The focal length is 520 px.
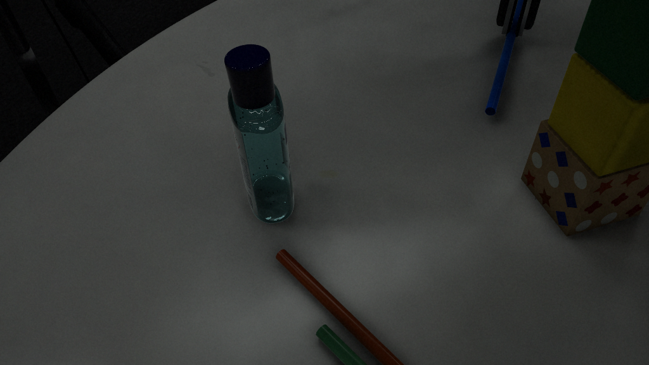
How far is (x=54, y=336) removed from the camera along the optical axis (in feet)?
0.964

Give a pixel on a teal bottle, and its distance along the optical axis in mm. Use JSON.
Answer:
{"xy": [264, 199], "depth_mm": 323}

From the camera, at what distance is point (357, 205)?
1.152 ft

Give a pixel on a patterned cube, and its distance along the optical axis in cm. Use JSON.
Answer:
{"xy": [549, 154], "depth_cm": 32.3}

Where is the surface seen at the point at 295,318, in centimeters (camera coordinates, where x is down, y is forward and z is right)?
(7.8, 29.6, -1.7)

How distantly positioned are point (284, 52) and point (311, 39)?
32 mm

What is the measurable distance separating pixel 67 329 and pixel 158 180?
0.119m

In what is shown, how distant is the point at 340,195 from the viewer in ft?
1.174

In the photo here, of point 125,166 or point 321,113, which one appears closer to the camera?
point 125,166

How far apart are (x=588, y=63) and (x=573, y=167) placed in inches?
2.41

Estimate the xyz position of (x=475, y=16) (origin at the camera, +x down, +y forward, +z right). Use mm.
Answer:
(-163, 510, 148)

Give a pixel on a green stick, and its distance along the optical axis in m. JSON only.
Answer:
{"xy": [328, 337], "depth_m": 0.278}

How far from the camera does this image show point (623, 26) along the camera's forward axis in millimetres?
247

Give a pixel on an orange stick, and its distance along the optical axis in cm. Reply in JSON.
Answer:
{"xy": [291, 265], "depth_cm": 31.1}

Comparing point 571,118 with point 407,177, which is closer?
point 571,118

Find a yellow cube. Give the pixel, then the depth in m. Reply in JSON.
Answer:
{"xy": [603, 122], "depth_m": 0.274}

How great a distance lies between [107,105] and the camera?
436 mm

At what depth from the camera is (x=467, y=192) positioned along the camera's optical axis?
1.167 feet

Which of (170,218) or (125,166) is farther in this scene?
(125,166)

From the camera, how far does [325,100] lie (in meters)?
0.430

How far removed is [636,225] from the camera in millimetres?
331

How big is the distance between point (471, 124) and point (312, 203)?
0.145 meters
